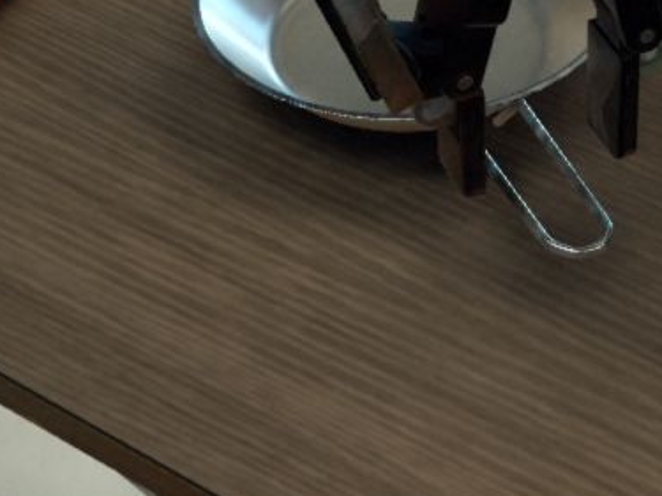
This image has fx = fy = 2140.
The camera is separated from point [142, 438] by 57 cm.
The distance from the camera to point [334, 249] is 62 cm.
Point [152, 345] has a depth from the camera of 60 cm.
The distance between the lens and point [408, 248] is 62 cm.
